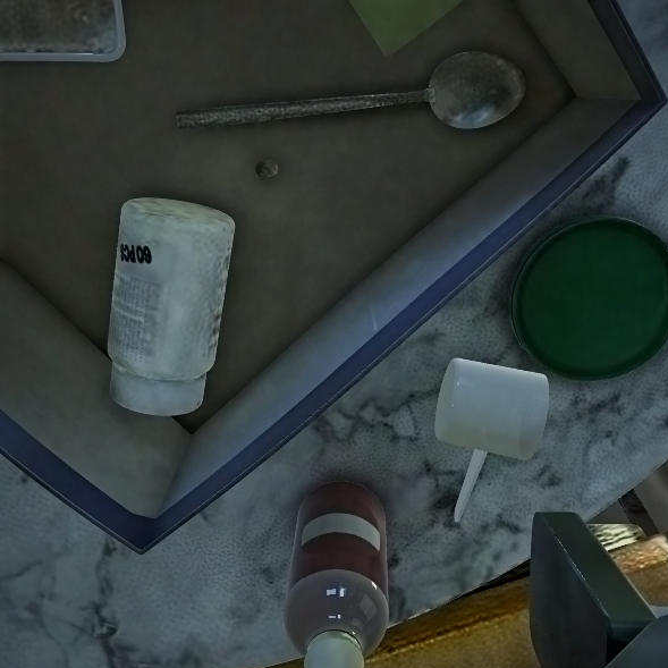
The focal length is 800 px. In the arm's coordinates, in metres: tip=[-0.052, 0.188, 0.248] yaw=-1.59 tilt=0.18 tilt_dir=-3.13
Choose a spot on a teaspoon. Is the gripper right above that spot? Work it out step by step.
Teaspoon: at (446, 91)
Spot straight below the gripper: (327, 233)
Gap right in the image ≈ 0.057 m
Gap up in the image ≈ 0.067 m
Image right, in the arm's axes = (cos(yaw), sin(yaw)) = (cos(-1.59), sin(-1.59)) = (-0.019, -1.000)
Image up, in the arm's axes = (-sin(yaw), cos(yaw)) = (1.000, -0.019)
Move = gap right * image right + gap up * image up = 0.057 * (-0.019, -1.000) + 0.067 * (1.000, -0.019) = (0.066, -0.058) m
New position = tip + move = (-0.052, 0.188) + (0.066, -0.058) = (0.014, 0.130) m
Distance to move = sqrt(0.066^2 + (-0.058)^2) = 0.088 m
Lined up (within 0.02 m)? 0.088 >= 0.02, so no
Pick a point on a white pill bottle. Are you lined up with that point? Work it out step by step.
White pill bottle: at (159, 335)
Spot straight below the gripper: (327, 233)
Gap right in the image ≈ -0.075 m
Gap up in the image ≈ -0.036 m
Image right, in the arm's axes = (cos(yaw), sin(yaw)) = (cos(-1.59), sin(-1.59)) = (-0.019, -1.000)
Image up, in the arm's axes = (-sin(yaw), cos(yaw)) = (1.000, -0.019)
Move = gap right * image right + gap up * image up = -0.075 * (-0.019, -1.000) + (-0.036) * (1.000, -0.019) = (-0.035, 0.076) m
New position = tip + move = (-0.052, 0.188) + (-0.035, 0.076) = (-0.087, 0.264) m
Distance to move = sqrt((-0.035)^2 + 0.076^2) = 0.084 m
Lined up (within 0.02 m)? 0.084 >= 0.02, so no
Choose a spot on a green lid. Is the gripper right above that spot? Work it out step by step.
Green lid: at (600, 299)
Spot straight below the gripper: (327, 233)
Gap right in the image ≈ 0.140 m
Gap up in the image ≈ -0.034 m
Image right, in the arm's axes = (cos(yaw), sin(yaw)) = (cos(-1.59), sin(-1.59)) = (-0.019, -1.000)
Image up, in the arm's axes = (-sin(yaw), cos(yaw)) = (1.000, -0.019)
Move = gap right * image right + gap up * image up = 0.140 * (-0.019, -1.000) + (-0.034) * (1.000, -0.019) = (-0.037, -0.139) m
New position = tip + move = (-0.052, 0.188) + (-0.037, -0.139) = (-0.089, 0.049) m
Distance to move = sqrt((-0.037)^2 + (-0.139)^2) = 0.144 m
Lined up (within 0.02 m)? 0.144 >= 0.02, so no
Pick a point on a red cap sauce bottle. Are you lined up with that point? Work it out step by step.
Red cap sauce bottle: at (328, 559)
Spot straight below the gripper: (327, 233)
Gap right in the image ≈ 0.001 m
Gap up in the image ≈ -0.139 m
Image right, in the arm's axes = (cos(yaw), sin(yaw)) = (cos(-1.59), sin(-1.59)) = (-0.019, -1.000)
Image up, in the arm's axes = (-sin(yaw), cos(yaw)) = (1.000, -0.019)
Move = gap right * image right + gap up * image up = 0.001 * (-0.019, -1.000) + (-0.139) * (1.000, -0.019) = (-0.139, 0.002) m
New position = tip + move = (-0.052, 0.188) + (-0.139, 0.002) = (-0.191, 0.190) m
Distance to move = sqrt((-0.139)^2 + 0.002^2) = 0.139 m
Lined up (within 0.02 m)? 0.139 >= 0.02, so no
